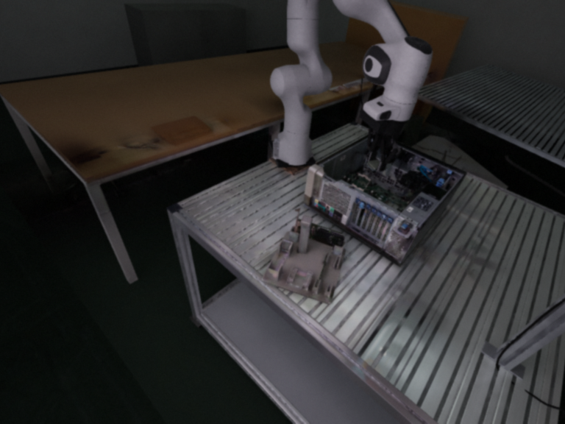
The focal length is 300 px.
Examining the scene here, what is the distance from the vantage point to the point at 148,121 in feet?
5.583

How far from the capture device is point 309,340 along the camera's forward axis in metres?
0.770

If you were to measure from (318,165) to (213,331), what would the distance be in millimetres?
956

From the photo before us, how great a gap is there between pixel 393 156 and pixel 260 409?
1240 millimetres

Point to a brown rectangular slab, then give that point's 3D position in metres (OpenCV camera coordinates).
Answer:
(187,124), at (-0.524, -0.491, 1.705)

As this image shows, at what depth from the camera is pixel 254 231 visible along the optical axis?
3.316 ft

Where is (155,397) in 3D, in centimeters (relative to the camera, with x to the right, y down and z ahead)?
(-55.5, 82.3, 136.4)

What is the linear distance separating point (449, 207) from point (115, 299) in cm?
177.4

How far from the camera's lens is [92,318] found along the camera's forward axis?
1628mm

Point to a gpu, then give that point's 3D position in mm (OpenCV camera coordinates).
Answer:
(332, 237), at (161, 80, 918)

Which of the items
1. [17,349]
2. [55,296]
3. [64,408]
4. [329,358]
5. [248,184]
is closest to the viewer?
[329,358]

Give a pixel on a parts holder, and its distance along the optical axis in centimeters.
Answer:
(292, 256), 92.9 centimeters

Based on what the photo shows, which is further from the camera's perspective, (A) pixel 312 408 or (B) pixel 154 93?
(B) pixel 154 93

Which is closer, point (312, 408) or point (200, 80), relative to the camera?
point (312, 408)

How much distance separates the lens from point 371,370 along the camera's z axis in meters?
0.689

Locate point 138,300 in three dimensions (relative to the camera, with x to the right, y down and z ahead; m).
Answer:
(-0.789, 0.492, 1.715)

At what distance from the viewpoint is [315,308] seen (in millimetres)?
818

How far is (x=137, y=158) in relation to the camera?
1.419m

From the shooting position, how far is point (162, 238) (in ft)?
6.796

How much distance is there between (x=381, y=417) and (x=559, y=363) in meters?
0.735
